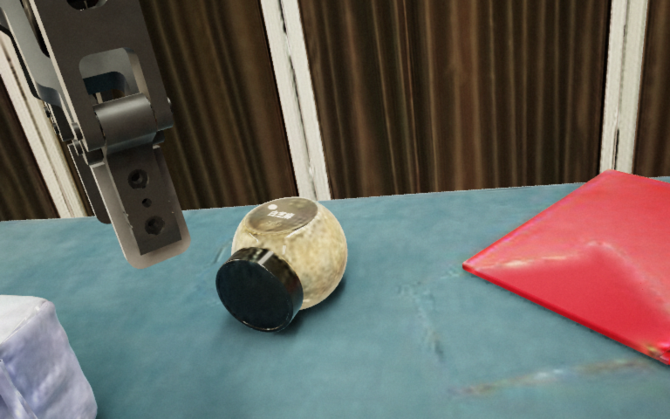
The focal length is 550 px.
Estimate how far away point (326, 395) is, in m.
0.35
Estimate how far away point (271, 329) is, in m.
0.41
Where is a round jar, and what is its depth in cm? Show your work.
Position in the image: (302, 236)
Edges: (252, 209), (340, 280)
Apparent span = √((340 - 252)² + (280 - 209)²) = 113 px
Physical span ≈ 9.2 cm
Distance from the camera = focal length × physical span / apparent span = 550 × 9.2 / 113 = 44.8 cm
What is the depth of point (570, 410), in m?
0.31
